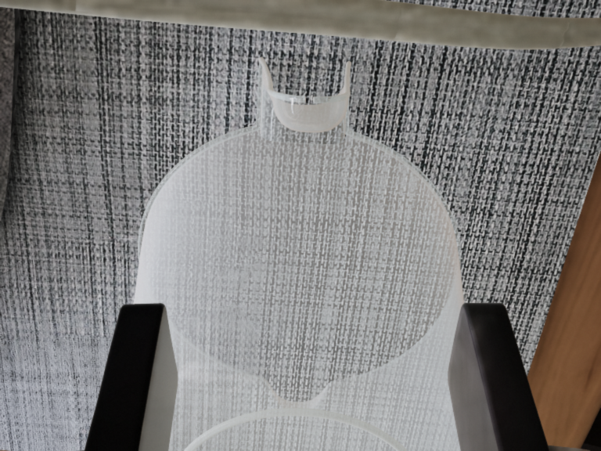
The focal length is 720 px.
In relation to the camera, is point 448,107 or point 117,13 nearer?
point 117,13

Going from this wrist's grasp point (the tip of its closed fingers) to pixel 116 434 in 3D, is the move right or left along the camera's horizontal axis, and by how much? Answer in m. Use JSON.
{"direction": "left", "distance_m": 0.028}

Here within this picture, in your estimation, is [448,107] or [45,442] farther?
[45,442]

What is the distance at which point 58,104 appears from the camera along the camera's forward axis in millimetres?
264

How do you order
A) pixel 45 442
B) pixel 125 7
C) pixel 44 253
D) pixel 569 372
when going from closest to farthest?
pixel 125 7 → pixel 44 253 → pixel 569 372 → pixel 45 442

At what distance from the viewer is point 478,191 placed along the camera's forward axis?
281mm

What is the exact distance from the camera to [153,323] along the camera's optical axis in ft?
0.373

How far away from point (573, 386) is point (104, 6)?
0.297 m

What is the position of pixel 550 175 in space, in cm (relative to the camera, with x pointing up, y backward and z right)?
(1.9, -27.6, 9.7)

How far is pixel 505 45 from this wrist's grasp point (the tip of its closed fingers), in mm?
64

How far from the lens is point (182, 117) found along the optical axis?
0.267 metres

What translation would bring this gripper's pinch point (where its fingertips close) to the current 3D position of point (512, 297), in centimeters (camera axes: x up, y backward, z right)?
(-1.3, -17.7, 8.8)

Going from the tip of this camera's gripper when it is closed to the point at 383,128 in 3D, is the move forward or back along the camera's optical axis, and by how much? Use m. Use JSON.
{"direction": "forward", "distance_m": 0.141}

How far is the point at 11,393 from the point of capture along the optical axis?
13.19 inches

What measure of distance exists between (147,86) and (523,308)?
0.181 meters

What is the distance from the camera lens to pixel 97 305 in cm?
31.0

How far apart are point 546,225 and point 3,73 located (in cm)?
21.1

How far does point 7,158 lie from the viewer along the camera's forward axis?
263 mm

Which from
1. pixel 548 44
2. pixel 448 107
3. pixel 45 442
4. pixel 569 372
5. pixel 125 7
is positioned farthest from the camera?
pixel 45 442

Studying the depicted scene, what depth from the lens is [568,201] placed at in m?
0.282

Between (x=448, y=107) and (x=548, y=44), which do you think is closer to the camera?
(x=548, y=44)

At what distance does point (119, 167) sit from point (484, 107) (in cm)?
14.1

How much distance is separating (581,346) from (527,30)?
222mm

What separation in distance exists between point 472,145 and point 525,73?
32mm

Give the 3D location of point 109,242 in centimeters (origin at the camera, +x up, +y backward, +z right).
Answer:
(-0.7, -29.4, -7.8)

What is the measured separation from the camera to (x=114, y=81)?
26.0cm

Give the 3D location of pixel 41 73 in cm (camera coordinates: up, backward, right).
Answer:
(5.5, -25.8, -9.3)
